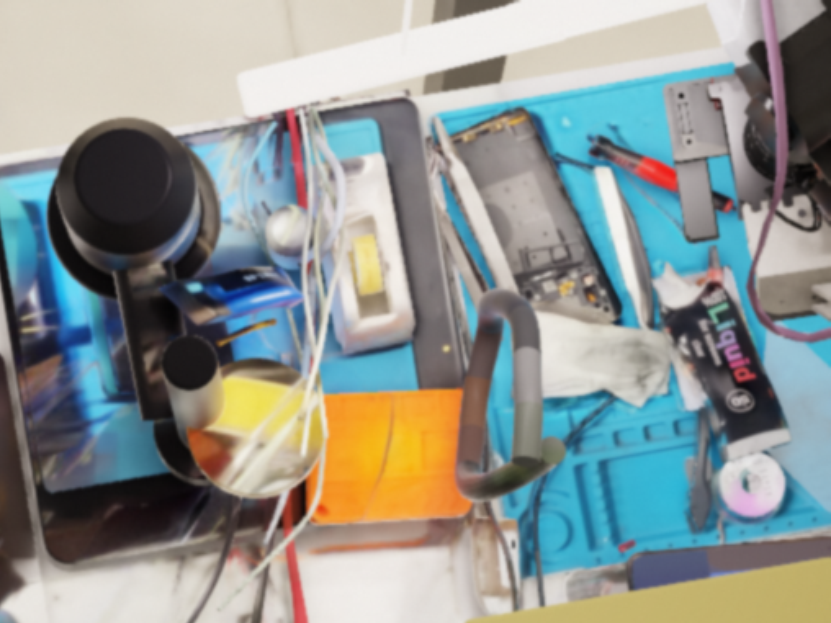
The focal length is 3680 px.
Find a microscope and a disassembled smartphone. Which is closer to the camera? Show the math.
Microscope: pixel (120, 211), depth: about 227.5 cm
Disassembled smartphone: pixel (540, 216), depth: about 252.3 cm
Comparison: 227.5 < 252.3
Answer: microscope
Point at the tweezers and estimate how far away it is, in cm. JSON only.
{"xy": [473, 278], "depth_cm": 252.3}
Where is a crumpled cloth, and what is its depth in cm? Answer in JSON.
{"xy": [607, 350], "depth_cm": 251.1}
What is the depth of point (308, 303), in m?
2.365
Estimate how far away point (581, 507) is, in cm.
250.8
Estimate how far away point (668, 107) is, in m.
2.309
